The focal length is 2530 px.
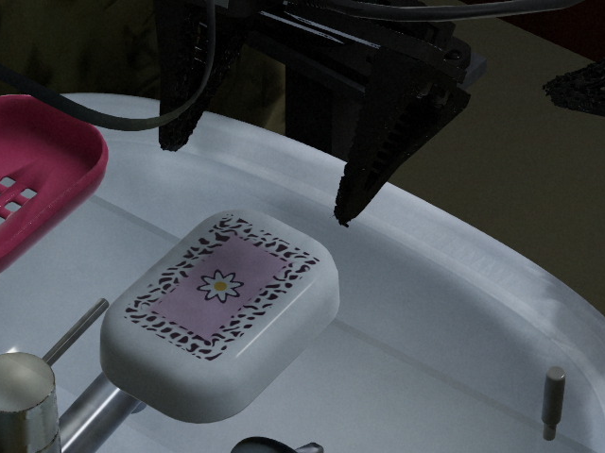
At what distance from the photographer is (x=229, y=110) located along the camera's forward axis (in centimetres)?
203.7

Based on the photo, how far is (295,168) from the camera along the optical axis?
5.320 ft

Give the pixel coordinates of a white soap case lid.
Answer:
[236,333]

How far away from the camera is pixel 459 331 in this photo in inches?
61.90

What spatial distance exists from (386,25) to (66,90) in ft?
2.449

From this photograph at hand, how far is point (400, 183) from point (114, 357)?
64.56 inches

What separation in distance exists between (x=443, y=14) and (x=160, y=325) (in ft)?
0.703

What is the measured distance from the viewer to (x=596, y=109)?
126.2cm

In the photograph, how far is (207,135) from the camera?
164.1 cm

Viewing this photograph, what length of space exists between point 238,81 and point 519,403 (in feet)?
1.852

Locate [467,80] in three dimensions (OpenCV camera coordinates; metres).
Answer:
(0.111, -0.098, 1.697)

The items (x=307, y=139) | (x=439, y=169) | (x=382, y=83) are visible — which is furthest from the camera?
(x=439, y=169)

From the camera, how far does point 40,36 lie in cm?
175.9

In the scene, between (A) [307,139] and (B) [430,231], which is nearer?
(B) [430,231]

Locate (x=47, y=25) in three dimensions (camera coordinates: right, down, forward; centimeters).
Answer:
(-17.8, -14.1, 176.1)

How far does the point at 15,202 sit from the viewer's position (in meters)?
1.254

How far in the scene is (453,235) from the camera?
157.0 centimetres

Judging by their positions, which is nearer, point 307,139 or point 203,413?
point 203,413
